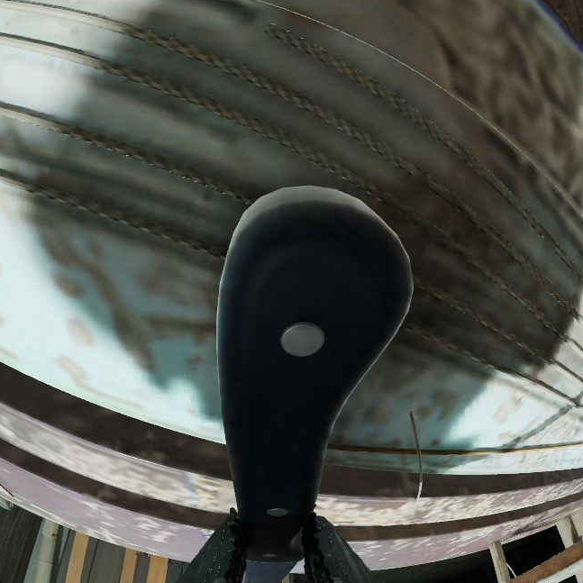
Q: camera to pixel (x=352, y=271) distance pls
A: 2.8 cm.
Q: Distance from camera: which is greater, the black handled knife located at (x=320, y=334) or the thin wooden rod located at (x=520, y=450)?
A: The thin wooden rod.
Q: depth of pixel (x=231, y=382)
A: 3.5 cm.
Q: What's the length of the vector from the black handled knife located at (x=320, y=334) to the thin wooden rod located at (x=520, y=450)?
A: 12.9 cm.
